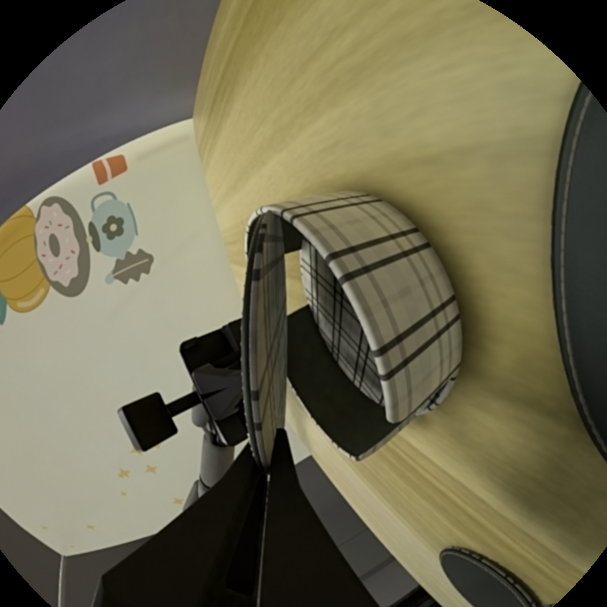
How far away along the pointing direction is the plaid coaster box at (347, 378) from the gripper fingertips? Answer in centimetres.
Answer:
6.5cm
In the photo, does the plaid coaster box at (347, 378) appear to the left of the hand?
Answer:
no
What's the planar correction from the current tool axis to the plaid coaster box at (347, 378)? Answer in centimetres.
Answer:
right 4.0cm / down 2.1cm
